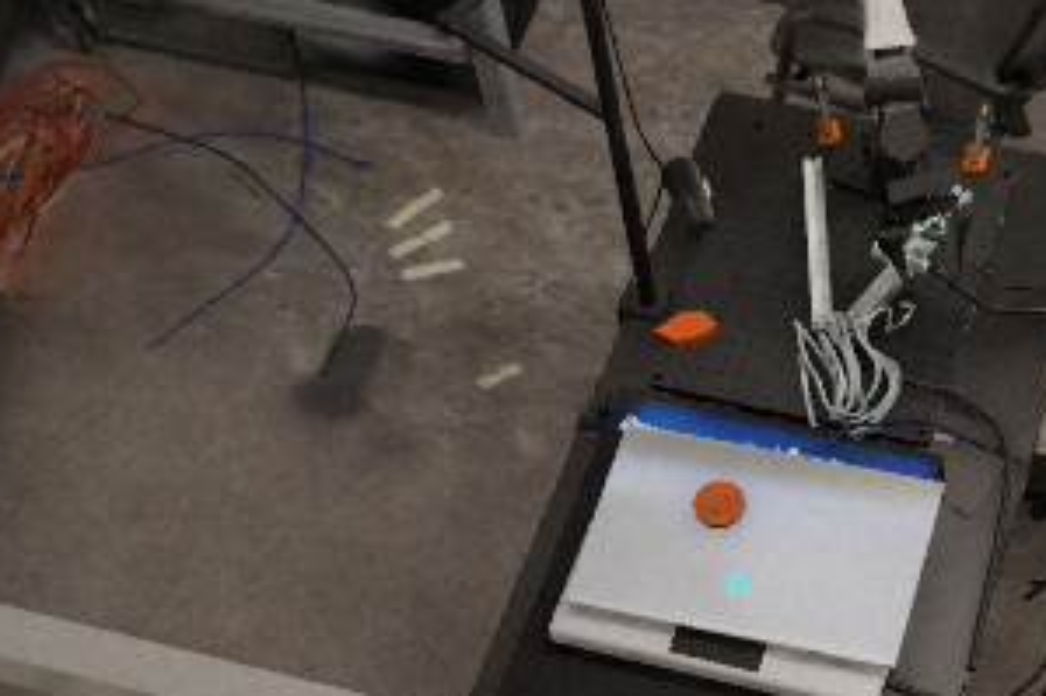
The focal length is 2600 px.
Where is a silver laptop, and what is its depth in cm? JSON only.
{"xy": [645, 589], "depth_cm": 305.2}
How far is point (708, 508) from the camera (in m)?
3.100
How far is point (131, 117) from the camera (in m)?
4.647
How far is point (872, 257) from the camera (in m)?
3.465
